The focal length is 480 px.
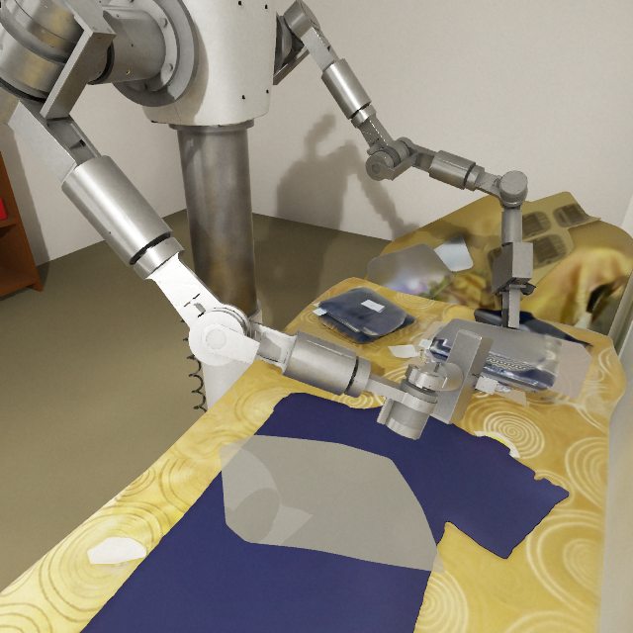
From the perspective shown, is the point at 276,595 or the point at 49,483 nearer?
the point at 276,595

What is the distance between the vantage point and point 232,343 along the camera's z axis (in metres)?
0.570

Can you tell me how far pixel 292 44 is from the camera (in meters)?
1.175

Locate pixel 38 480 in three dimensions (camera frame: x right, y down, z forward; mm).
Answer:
(-1034, 608, 1785)

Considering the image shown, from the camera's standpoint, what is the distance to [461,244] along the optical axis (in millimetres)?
2514

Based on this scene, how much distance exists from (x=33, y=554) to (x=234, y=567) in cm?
123.8

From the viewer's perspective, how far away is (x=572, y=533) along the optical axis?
28.81 inches

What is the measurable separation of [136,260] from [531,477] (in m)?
0.719

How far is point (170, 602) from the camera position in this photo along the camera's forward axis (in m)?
0.628

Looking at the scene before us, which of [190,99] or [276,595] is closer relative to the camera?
[276,595]

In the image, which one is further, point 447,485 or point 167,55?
point 447,485

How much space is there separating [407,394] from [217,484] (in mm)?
351

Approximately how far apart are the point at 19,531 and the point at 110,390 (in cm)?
74.0

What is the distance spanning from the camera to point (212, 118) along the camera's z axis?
2.731ft

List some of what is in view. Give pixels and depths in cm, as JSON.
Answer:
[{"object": "white paper sheet", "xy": [454, 251], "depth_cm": 250.1}, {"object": "bagged garment", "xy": [358, 316], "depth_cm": 120.1}, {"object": "flat grey sheet", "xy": [322, 517], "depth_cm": 70.0}]

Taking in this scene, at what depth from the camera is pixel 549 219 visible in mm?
2377

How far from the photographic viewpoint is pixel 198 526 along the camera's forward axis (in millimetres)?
725

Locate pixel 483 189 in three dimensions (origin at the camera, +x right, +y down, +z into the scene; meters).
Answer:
(0.408, -0.311, 1.175)
